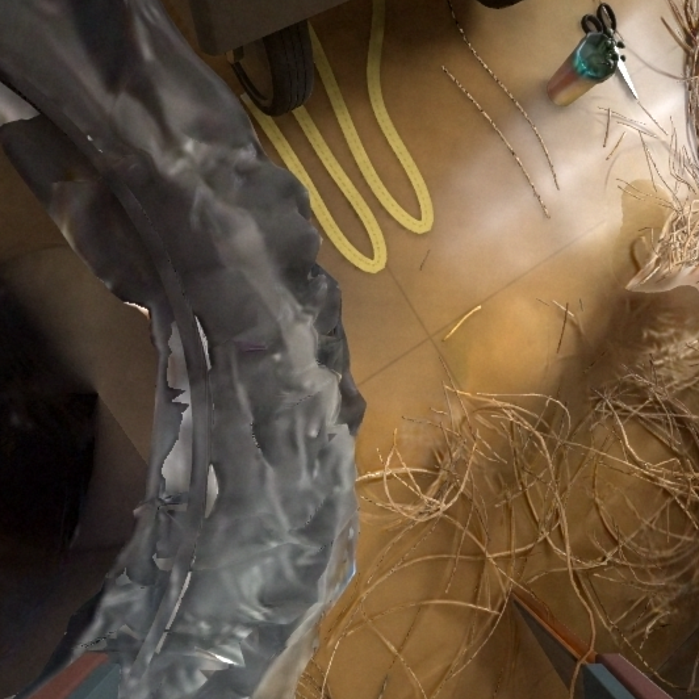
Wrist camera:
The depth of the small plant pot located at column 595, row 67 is 0.532m.
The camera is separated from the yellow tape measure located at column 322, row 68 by 0.516m.
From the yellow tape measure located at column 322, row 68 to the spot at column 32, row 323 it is 0.482m.
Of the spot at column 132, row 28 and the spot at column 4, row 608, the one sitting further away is the spot at column 4, row 608.
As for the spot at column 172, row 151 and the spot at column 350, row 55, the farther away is the spot at column 350, row 55.
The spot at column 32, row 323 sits 0.431m from the camera.
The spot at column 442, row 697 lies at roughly 0.509m from the camera.
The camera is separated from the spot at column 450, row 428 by 0.530m.
